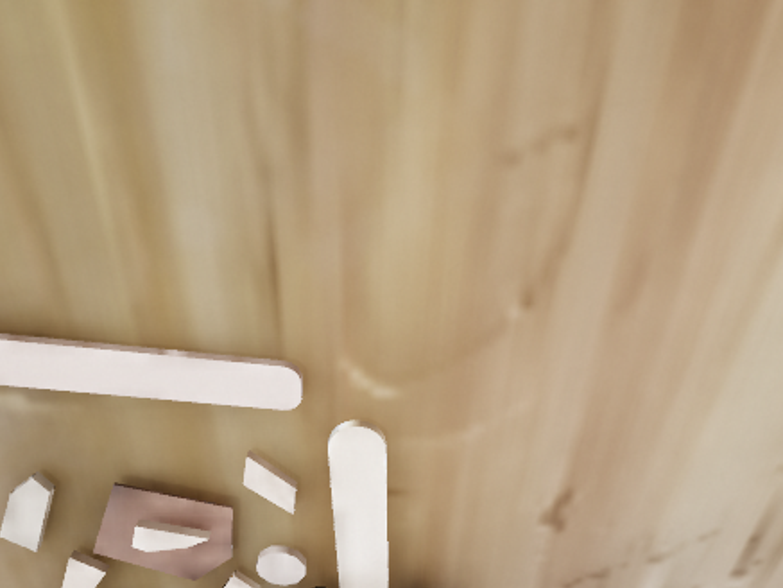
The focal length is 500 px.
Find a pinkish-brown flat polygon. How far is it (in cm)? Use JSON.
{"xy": [129, 497], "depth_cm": 9.0}
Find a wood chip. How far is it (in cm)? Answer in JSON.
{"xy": [282, 486], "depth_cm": 8.9}
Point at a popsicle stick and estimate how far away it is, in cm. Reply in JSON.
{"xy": [368, 535], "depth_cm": 9.5}
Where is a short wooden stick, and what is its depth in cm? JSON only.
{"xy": [131, 363], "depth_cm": 7.7}
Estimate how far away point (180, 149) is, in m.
0.065
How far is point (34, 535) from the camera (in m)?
0.094
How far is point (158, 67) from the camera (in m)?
0.060
